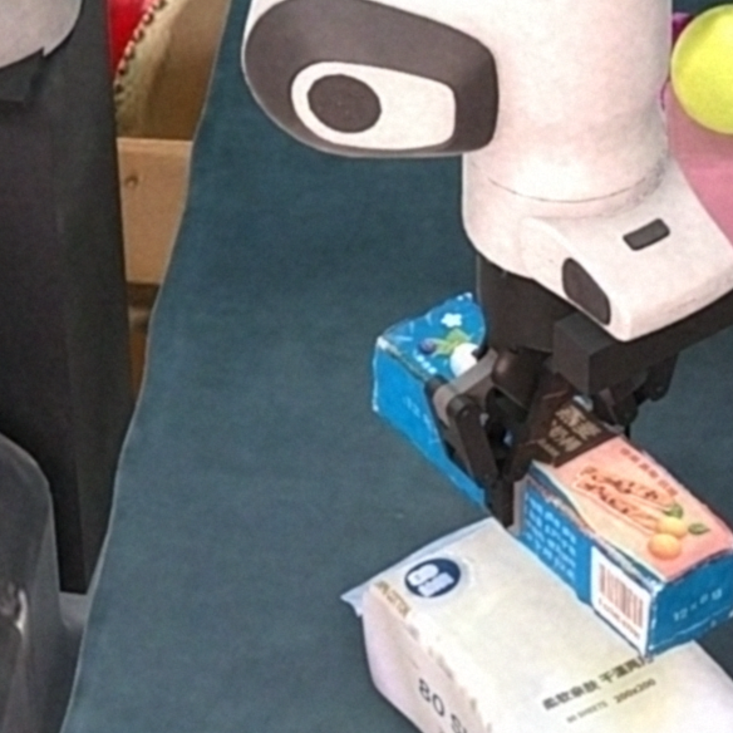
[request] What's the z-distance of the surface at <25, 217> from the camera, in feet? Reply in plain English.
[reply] The distance between the lens and the surface at <25, 217> is 8.6 feet.
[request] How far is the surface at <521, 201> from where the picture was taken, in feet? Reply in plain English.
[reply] From the viewpoint of this photo, the surface at <521, 201> is 6.4 feet away.
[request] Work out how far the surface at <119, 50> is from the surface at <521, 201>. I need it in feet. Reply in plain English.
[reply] The 3D distance between the surface at <119, 50> and the surface at <521, 201> comes to 3.7 feet.
